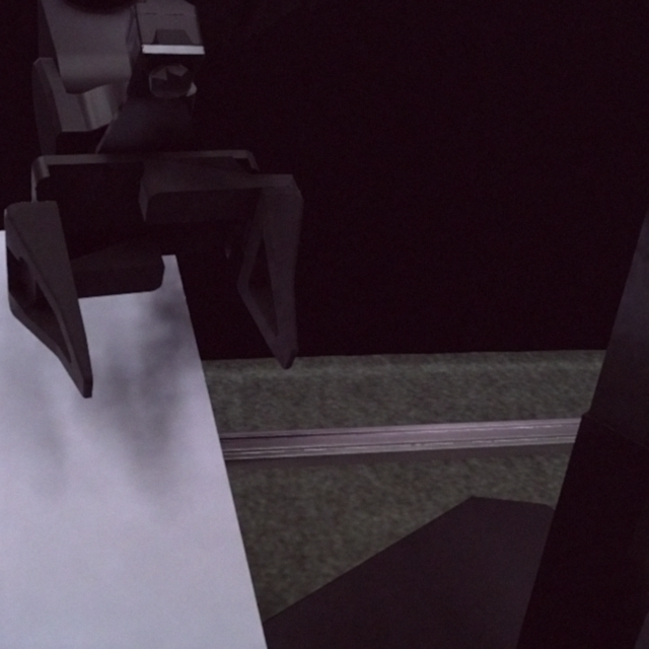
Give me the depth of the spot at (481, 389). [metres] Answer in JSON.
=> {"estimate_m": 1.66}
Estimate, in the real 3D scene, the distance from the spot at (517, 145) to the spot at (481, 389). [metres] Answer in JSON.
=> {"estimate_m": 0.49}
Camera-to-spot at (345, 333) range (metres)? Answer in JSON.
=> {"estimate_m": 1.63}
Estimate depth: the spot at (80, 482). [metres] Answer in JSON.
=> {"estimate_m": 0.35}
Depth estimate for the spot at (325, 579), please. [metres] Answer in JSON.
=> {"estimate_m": 1.16}
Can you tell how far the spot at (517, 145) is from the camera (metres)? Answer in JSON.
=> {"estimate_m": 1.49}
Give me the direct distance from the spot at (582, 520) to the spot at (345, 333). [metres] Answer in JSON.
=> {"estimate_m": 1.13}
